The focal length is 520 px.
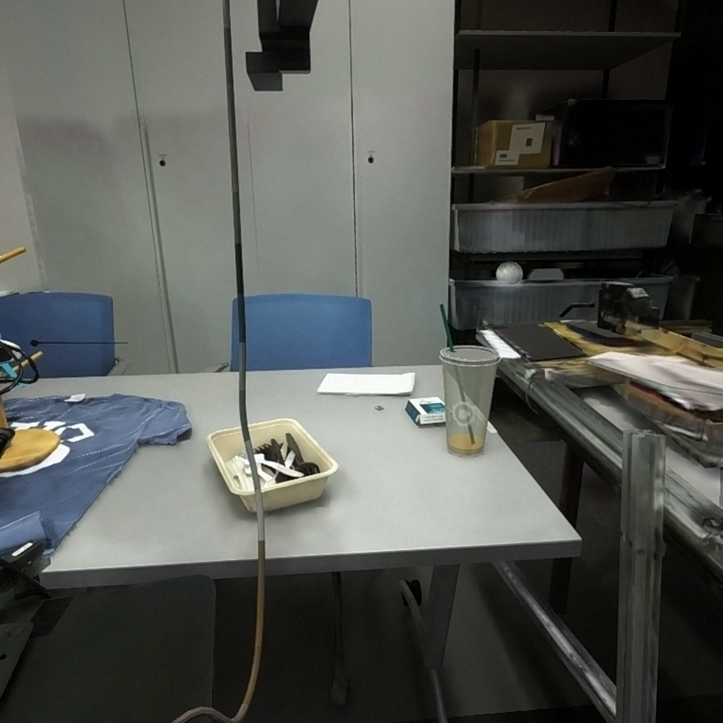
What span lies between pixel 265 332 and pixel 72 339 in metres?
0.649

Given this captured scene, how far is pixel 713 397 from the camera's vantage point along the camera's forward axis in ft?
2.831

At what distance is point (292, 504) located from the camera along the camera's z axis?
72.2 centimetres

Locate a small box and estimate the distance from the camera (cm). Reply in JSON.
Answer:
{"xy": [436, 411], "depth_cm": 99.9}

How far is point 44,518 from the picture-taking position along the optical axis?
2.287 feet

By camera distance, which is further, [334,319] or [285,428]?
[334,319]

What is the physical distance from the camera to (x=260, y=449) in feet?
2.749

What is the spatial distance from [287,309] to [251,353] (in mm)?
178

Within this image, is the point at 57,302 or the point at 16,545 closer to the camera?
the point at 16,545

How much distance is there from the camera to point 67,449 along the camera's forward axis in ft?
2.907

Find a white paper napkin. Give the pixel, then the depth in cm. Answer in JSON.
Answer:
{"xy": [402, 381], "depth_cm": 121.9}

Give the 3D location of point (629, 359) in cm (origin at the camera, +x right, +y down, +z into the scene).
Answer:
(55.5, -0.5, 107.8)

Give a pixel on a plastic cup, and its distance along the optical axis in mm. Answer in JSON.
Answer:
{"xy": [469, 433], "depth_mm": 849}

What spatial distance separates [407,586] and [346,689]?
331mm

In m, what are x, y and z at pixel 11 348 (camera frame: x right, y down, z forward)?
(-0.447, -0.016, 0.664)

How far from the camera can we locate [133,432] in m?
0.965

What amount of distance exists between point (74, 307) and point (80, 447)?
3.198 ft

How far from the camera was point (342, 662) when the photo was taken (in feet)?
4.020

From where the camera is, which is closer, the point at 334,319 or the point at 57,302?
the point at 334,319

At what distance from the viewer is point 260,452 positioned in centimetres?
82.9
